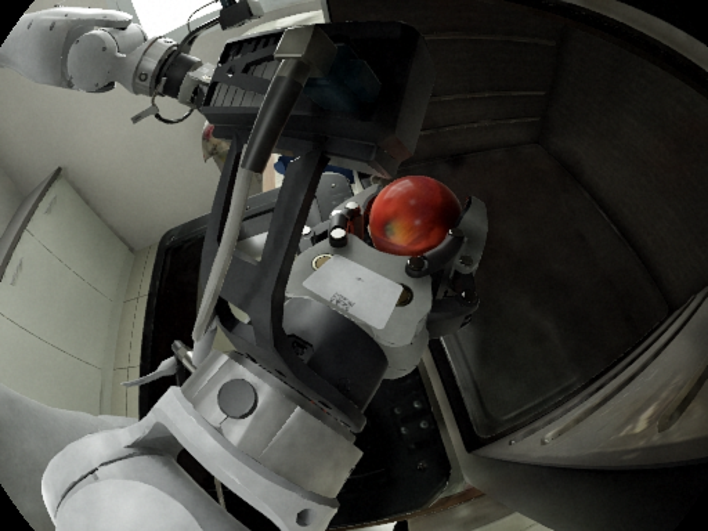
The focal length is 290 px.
Say which is nearer to the lens: pixel <228, 275> or pixel <569, 29>.
pixel <228, 275>
Find the real distance, not the image one, between pixel <524, 136> and pixel <228, 275>. (Unit: cm)
36.3 cm
Camera distance of pixel <524, 136> (cm)?
28.7 cm
Which is closest to the camera between pixel <439, 271> and pixel <250, 306>?
pixel <250, 306>
Please tell me the depth of pixel <221, 177> as seen from the camera. (Unit: cm)
7.8 cm
Q: distance between pixel <439, 271> and pixel <221, 177> (cm)?
10.4 cm
Report the point-to-point distance between pixel <250, 306> and pixel <306, 201>. (Unit: cm)
3.3 cm
What's the camera depth reading for pixel <306, 201> (cm)?
6.8 cm
